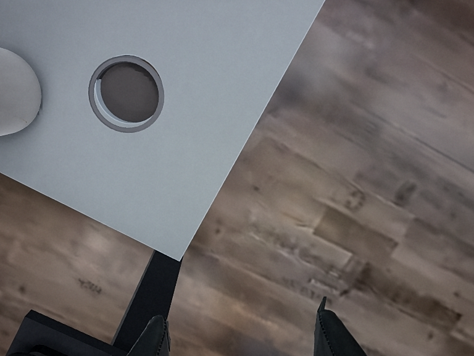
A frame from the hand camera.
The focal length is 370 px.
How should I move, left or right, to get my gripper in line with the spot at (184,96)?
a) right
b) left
b)
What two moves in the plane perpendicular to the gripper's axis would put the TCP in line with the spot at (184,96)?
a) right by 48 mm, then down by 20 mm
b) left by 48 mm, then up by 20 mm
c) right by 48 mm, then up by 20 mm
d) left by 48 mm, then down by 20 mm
d)
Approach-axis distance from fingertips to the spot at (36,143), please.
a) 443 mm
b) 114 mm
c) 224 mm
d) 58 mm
c)
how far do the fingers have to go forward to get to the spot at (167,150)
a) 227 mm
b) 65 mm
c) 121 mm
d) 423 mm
a)
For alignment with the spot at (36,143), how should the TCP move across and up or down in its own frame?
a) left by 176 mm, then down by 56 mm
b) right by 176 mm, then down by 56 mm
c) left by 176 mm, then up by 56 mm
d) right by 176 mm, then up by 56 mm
a)
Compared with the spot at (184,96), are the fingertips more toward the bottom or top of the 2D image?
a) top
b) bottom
b)
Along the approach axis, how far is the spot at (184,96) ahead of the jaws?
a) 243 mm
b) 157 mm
a)
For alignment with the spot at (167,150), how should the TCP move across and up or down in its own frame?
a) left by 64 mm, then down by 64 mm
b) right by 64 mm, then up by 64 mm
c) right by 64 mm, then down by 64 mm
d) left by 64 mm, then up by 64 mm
a)
